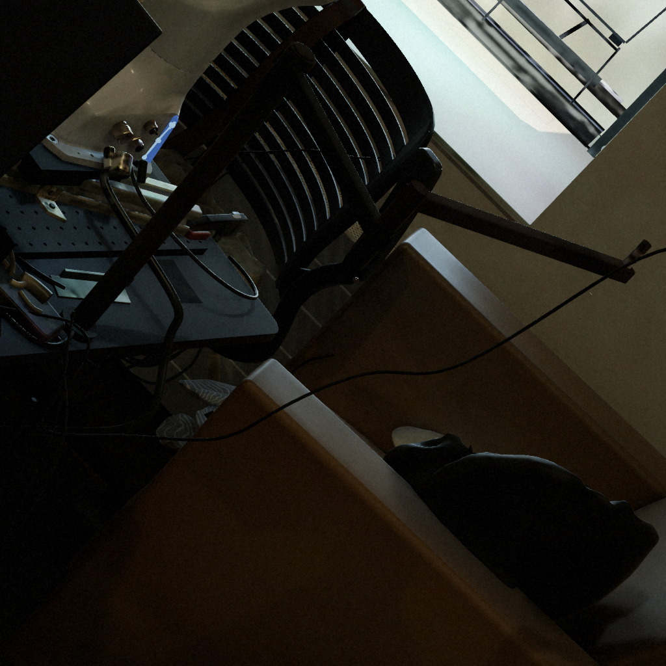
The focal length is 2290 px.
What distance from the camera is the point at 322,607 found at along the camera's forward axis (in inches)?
115.71

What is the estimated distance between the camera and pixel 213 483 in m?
2.94

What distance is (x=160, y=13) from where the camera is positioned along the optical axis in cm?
271.2

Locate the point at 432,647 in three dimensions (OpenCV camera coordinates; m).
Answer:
(0.126, 0.400, 2.906)

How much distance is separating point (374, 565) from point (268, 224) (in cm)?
78.2

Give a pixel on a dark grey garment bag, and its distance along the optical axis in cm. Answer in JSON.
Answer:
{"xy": [479, 501], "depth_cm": 291.0}

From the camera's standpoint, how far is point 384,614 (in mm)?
2914

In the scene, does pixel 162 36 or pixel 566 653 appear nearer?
pixel 162 36

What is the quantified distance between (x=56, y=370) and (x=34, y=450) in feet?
0.78

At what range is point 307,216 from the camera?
341.9cm

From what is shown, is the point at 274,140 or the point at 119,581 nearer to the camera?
the point at 119,581

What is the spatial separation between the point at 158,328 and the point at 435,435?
912mm

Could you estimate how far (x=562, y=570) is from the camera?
2.92m

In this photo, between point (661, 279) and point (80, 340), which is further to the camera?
point (661, 279)

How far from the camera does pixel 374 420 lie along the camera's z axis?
141.02 inches

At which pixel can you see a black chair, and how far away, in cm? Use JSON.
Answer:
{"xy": [292, 291], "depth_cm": 337.9}

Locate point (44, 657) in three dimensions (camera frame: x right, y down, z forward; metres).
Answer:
(-0.391, 0.440, 3.101)

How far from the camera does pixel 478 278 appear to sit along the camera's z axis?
3711mm

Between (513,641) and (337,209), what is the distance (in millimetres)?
785
